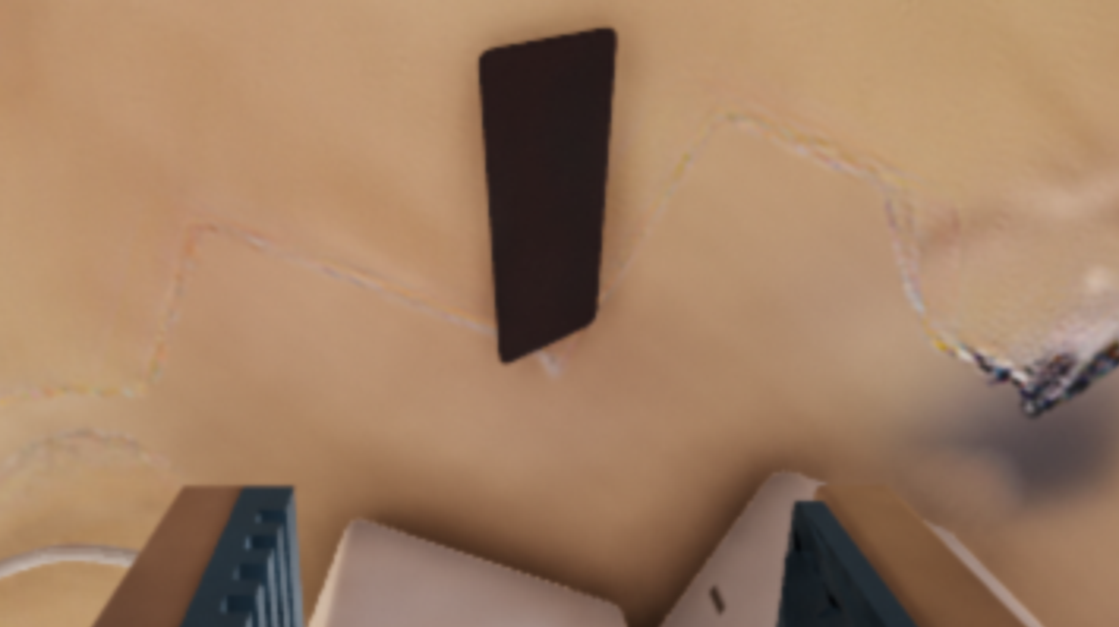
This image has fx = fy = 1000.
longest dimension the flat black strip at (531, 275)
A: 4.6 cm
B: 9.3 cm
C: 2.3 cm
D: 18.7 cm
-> A
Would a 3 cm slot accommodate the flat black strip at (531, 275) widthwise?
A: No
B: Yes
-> B
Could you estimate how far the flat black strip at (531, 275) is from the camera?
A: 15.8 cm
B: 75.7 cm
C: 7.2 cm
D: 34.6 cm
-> A
